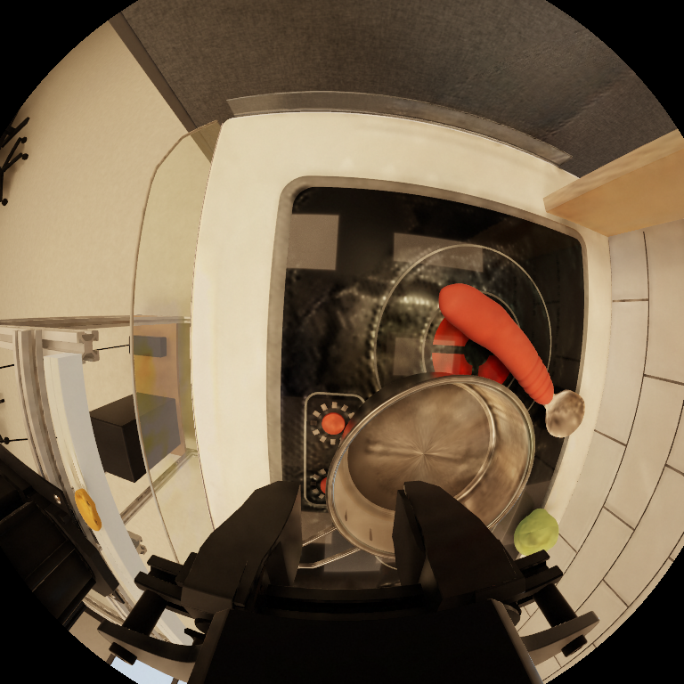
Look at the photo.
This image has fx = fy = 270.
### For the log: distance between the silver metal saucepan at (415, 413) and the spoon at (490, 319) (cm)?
6

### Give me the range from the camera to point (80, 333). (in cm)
11

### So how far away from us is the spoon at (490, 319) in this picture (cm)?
11

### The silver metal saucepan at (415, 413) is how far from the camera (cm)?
13

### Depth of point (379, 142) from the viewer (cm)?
12

